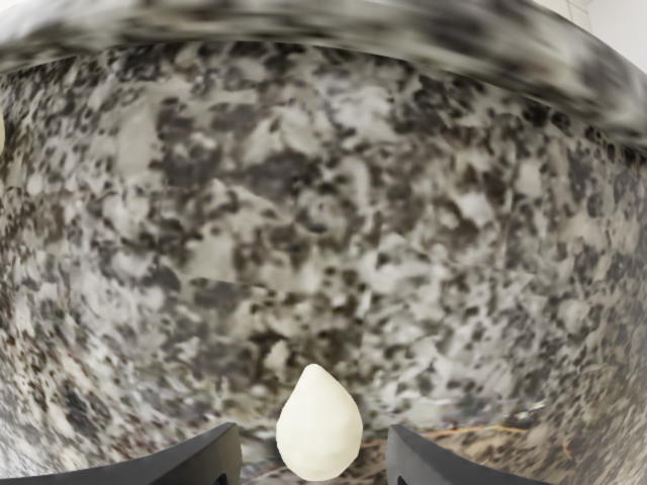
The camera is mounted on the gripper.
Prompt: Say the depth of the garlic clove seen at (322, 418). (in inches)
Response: 2.6 inches

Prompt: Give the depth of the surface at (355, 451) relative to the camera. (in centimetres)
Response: 7.0 centimetres

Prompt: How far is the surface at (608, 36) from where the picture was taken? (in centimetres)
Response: 78.8 centimetres

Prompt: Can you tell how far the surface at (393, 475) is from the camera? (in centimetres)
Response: 6.1 centimetres

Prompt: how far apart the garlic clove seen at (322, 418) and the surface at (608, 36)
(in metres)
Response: 1.785 metres

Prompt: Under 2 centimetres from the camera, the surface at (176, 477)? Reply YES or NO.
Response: NO

